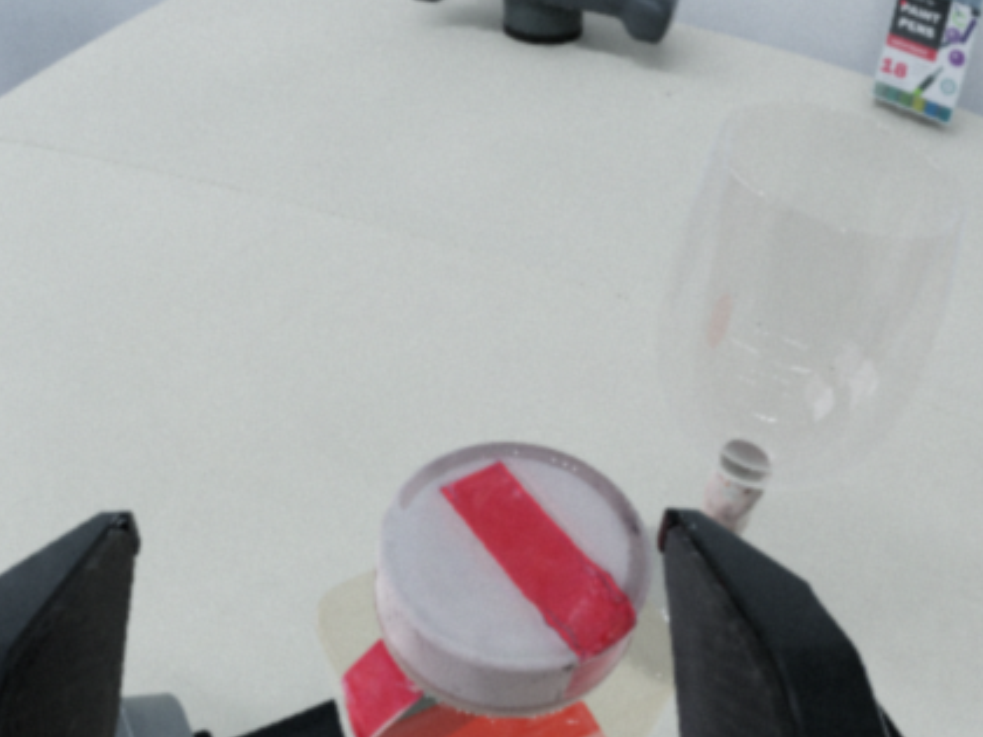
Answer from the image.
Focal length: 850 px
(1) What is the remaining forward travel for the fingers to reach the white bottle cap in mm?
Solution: 10 mm
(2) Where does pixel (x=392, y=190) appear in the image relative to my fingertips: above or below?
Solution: above
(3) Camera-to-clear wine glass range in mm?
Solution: 166 mm
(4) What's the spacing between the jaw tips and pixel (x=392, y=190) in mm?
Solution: 409 mm
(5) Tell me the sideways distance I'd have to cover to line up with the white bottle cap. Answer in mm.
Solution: right 9 mm
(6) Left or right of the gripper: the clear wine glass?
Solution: right
